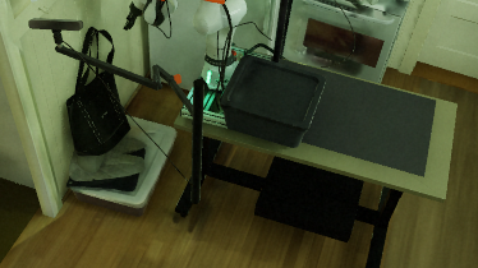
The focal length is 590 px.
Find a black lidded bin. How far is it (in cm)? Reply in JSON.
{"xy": [260, 92], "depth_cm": 251.9}
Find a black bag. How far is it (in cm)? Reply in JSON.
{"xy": [111, 125], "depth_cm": 311.3}
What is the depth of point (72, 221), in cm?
308.0
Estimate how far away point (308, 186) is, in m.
3.099
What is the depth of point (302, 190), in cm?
307.9
